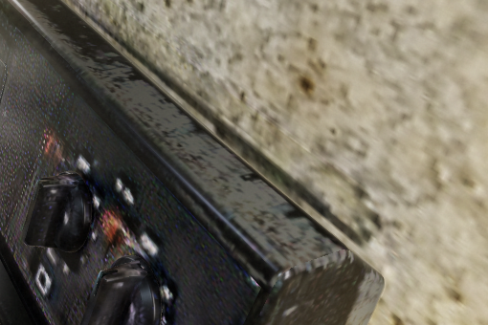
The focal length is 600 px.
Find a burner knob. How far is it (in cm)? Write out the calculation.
Pixel: (134, 302)
Edges: (91, 294), (161, 318)
Size in the image = √((161 - 91)² + (318 - 294)²) = 74 px
Real size ≈ 3.3 cm
Distance from the camera = focal length · real size / size in the image = 600 · 3.3 / 74 = 26.8 cm
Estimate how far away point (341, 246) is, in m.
0.24
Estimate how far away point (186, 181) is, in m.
0.26
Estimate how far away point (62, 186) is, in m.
0.32
